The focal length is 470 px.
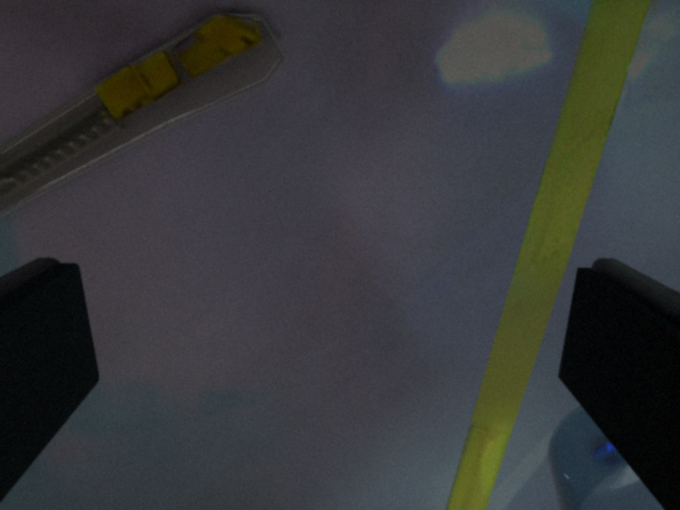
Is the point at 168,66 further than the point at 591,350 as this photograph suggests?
Yes

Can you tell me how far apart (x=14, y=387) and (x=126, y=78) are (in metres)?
0.112

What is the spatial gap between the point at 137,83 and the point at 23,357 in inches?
4.21

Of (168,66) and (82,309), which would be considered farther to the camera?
(168,66)

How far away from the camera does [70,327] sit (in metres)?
0.072

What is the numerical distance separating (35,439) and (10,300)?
1.9 centimetres

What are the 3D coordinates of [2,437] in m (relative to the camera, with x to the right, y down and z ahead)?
(-0.041, 0.022, 0.057)

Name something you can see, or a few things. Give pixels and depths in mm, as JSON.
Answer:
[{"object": "utility knife", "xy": [135, 96], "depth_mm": 144}]

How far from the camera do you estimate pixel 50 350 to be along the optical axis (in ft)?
0.218

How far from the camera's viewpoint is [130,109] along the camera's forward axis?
14.6cm

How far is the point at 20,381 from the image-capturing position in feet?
0.198

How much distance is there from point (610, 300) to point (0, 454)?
0.081 meters

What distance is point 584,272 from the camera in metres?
0.073

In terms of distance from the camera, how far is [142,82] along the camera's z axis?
14.1 centimetres

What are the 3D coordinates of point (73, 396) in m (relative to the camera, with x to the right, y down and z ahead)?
(-0.041, 0.022, 0.073)

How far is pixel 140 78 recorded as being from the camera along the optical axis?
5.54 inches

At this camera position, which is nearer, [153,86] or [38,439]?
[38,439]

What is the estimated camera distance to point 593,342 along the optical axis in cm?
7.0
